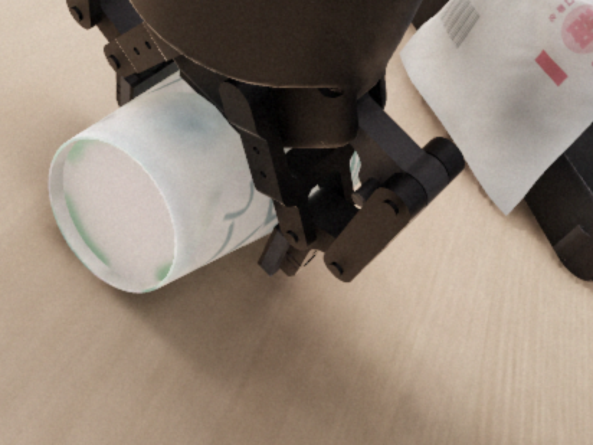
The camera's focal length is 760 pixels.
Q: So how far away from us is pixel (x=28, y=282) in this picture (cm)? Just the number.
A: 24.0
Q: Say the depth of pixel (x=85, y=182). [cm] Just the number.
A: 24.5
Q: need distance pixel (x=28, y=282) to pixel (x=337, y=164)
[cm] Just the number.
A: 10.2
